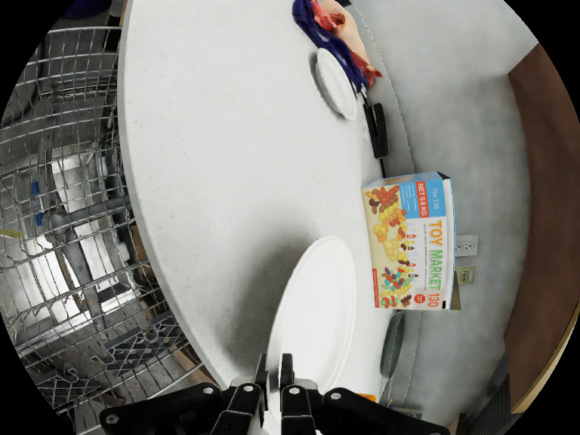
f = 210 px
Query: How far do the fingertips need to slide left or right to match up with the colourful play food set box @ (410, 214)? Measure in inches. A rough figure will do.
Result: 9 in right
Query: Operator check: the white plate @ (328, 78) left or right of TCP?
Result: right
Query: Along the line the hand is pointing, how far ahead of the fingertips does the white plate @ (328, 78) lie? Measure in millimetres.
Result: around 177 mm
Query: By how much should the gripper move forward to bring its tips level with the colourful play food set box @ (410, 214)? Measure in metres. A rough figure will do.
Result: around 0.21 m
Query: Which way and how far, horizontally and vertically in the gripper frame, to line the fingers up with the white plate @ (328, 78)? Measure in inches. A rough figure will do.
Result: 3 in right / 15 in up
